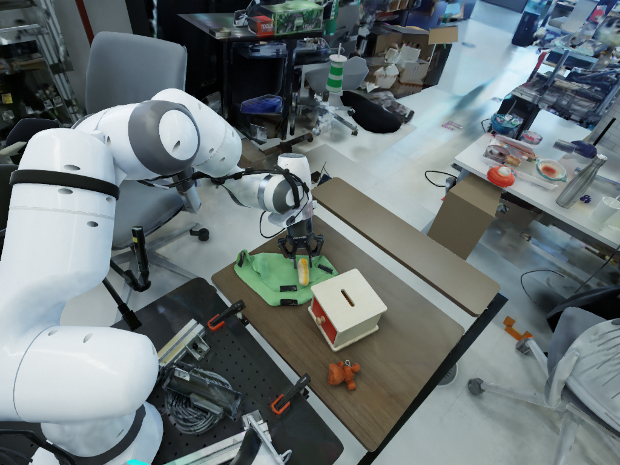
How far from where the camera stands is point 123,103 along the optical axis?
4.832 feet

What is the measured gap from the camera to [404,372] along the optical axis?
35.21 inches

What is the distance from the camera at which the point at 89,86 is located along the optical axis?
4.794 feet

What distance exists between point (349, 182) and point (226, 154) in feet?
6.522

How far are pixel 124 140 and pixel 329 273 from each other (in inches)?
29.03

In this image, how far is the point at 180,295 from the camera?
38.29 inches

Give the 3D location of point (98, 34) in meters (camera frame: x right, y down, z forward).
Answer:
(-0.812, -0.763, 1.331)

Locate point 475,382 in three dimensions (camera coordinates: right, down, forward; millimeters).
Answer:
(750, 679, 1567)

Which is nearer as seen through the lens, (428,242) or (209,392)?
(209,392)

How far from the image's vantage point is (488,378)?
1.636 meters

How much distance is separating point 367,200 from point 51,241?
0.919 metres

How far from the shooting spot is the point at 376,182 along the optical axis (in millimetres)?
2597

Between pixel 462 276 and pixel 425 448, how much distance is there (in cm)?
87.6

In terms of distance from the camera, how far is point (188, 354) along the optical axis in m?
0.850

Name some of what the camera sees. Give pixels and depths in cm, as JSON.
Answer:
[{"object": "plush toy", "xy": [344, 375], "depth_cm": 84.8}, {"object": "light grey chair", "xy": [594, 359], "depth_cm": 109.8}, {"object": "wooden toy coin box", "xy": [329, 312], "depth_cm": 86.9}]

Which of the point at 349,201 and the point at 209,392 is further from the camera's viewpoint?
the point at 349,201

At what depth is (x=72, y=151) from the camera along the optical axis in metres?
0.412

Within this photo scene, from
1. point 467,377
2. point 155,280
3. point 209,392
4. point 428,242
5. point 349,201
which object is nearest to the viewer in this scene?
point 209,392
